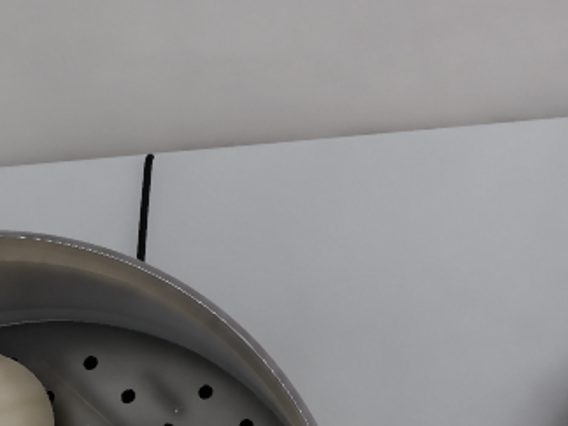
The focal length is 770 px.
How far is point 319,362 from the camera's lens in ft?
1.619

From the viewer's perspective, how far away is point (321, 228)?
0.541 m

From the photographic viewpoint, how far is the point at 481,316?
0.495 m

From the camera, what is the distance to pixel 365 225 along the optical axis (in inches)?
21.17

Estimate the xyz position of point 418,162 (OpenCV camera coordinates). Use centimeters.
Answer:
(9.8, -3.6, 55.8)

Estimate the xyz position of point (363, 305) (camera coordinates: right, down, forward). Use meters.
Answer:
(0.054, 0.062, 0.509)

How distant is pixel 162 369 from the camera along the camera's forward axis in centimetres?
35.6

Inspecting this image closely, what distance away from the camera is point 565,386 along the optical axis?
0.465 metres

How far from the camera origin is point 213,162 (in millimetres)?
578

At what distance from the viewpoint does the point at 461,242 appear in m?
0.522

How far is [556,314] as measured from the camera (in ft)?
1.603
